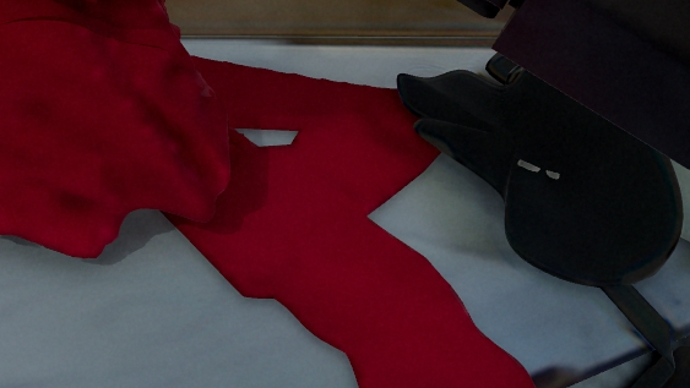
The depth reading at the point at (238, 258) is forty-two centimetres.
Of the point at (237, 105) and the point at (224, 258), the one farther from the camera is the point at (237, 105).
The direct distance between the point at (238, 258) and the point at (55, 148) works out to twelve centimetres.
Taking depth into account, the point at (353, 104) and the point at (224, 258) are twenty-five centimetres apart.
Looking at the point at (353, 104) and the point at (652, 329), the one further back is the point at (353, 104).
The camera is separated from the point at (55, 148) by thirty-six centimetres.
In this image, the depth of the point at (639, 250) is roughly fifty-five centimetres.
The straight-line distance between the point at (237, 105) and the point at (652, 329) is thirty-five centimetres.
